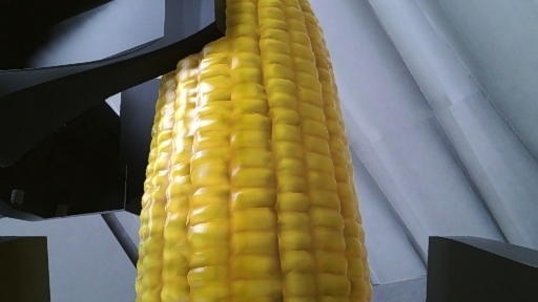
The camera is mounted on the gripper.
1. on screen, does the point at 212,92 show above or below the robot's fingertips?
above
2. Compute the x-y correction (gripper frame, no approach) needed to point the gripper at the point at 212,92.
7 mm left and 38 mm up
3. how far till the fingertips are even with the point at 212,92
18 mm
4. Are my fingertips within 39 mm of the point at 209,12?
no
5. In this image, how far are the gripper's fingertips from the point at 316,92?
49 mm
